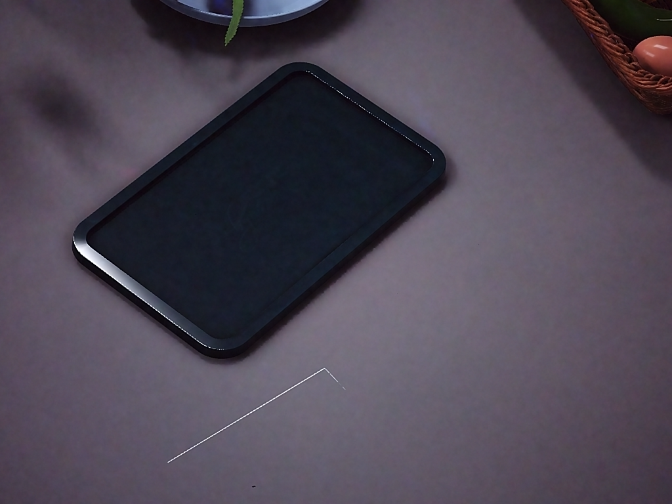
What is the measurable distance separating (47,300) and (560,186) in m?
0.405

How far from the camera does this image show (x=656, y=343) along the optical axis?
1.806 meters

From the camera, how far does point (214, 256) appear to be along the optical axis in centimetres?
181.8

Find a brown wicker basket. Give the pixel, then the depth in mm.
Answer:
(620,63), 1903 mm

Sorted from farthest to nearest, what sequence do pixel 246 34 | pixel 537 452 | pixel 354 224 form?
pixel 246 34 → pixel 354 224 → pixel 537 452

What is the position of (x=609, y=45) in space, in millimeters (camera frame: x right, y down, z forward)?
(211, -159, 1912)

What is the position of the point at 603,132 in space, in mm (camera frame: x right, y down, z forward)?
(209, -94, 1937)

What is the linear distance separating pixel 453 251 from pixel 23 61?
1.228ft

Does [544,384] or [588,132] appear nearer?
[544,384]

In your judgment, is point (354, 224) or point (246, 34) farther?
point (246, 34)

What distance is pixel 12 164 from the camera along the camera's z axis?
186.7 cm

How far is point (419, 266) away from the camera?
72.22 inches

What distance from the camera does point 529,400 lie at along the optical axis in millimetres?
1763

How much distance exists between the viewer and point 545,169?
1.907m

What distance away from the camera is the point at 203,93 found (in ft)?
6.331

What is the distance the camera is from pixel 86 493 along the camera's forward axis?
1.682 meters

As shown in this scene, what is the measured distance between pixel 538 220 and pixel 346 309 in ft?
0.572

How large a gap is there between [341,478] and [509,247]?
251mm
